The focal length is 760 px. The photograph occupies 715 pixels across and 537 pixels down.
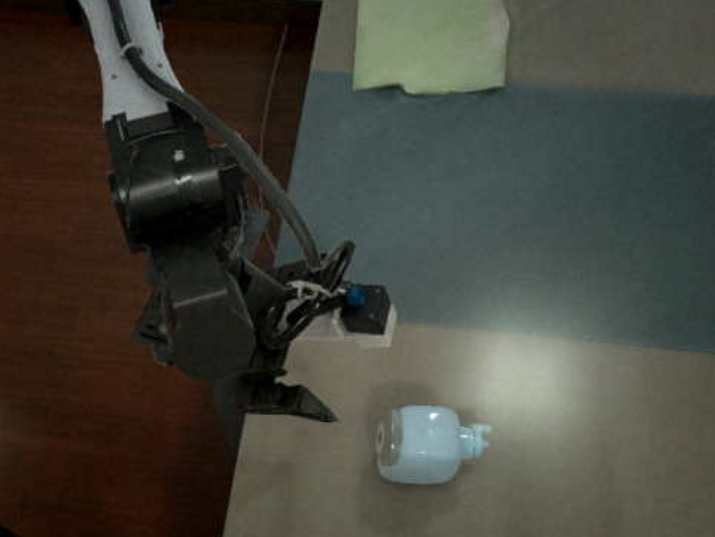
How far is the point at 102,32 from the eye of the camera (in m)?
0.54

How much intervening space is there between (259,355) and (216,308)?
0.13 m

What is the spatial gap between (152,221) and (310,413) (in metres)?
0.23

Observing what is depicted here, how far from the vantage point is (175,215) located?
51.0cm

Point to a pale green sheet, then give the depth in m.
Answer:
(440,51), 1.138 m

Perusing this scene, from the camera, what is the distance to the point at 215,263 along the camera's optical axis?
1.618 feet

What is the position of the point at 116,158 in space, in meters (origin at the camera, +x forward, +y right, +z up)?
(0.496, -0.162, 0.074)

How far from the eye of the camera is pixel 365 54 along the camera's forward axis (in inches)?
44.64

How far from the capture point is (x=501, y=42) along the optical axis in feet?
3.77

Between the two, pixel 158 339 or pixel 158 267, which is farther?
pixel 158 339

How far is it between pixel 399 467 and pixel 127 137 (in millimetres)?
411

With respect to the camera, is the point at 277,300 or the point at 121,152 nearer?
the point at 121,152

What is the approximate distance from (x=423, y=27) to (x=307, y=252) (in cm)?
78.9

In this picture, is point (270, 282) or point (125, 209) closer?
point (125, 209)

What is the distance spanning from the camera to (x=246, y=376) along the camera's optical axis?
599 mm

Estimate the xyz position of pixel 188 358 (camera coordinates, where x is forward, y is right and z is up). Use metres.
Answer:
(0.489, -0.112, -0.059)

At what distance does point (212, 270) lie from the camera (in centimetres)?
48.7

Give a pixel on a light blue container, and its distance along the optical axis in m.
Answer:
(402,449), 0.711 m

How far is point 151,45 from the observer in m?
0.54
